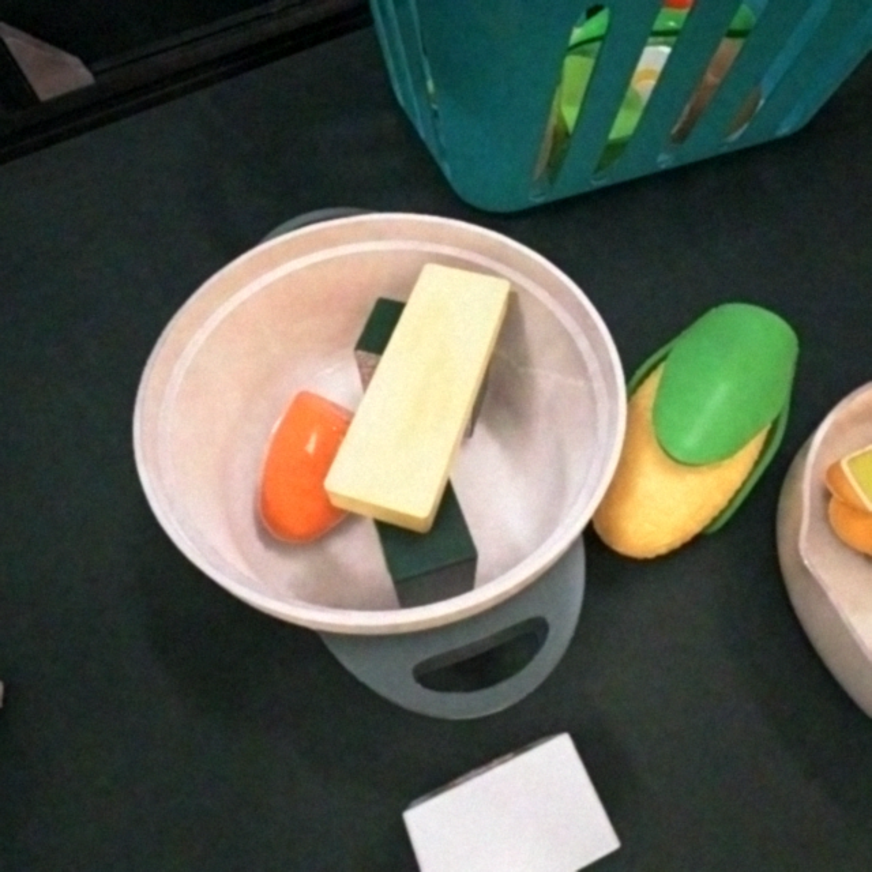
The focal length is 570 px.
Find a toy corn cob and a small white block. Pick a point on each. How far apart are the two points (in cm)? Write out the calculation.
Toy corn cob: pixel (701, 382), depth ≈ 15.2 cm
Small white block: pixel (544, 810), depth ≈ 11.1 cm
Difference in the image plane ≈ 10.0 cm
Depth difference = 15.2 - 11.1 = 4.1 cm
Straight-line distance = √(difference in the image plane² + depth difference²) = √(10.0² + 4.1²) = 10.8 cm
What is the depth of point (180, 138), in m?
0.281
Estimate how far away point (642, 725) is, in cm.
15.0
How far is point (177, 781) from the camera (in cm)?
14.5
